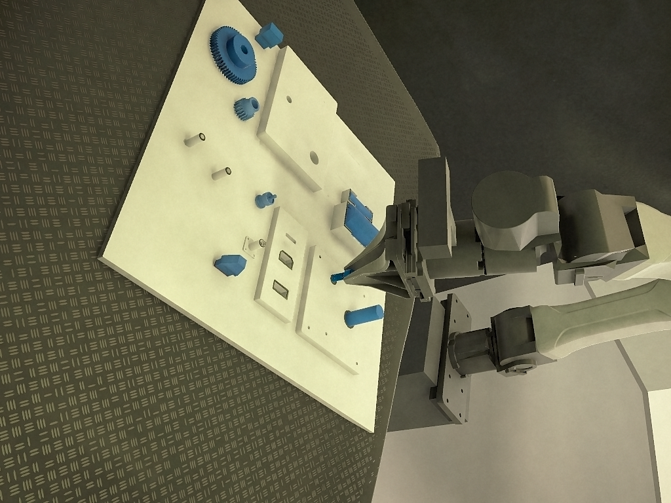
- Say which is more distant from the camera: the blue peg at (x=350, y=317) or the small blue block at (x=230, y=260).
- the blue peg
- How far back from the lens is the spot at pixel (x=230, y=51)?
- 26.2 inches
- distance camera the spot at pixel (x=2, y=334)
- 16.3 inches
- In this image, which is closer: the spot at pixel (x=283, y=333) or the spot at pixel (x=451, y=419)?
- the spot at pixel (x=283, y=333)
